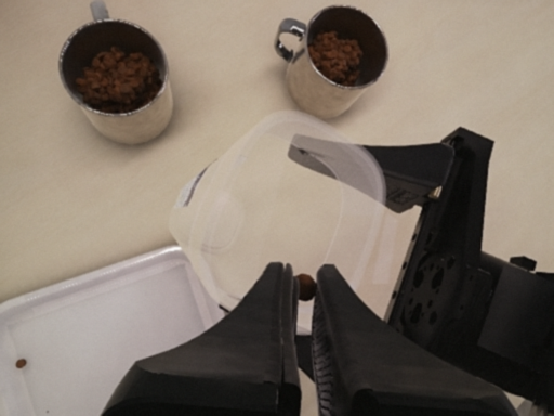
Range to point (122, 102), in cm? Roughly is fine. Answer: Point (122, 102) sits about 34 cm away.
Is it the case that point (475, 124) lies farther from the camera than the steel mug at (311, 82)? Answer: yes
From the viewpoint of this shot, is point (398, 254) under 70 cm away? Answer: yes
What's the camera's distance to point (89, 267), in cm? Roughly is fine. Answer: 35 cm, roughly.
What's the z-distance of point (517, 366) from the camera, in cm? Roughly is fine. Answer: Around 16 cm.
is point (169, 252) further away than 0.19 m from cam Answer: yes
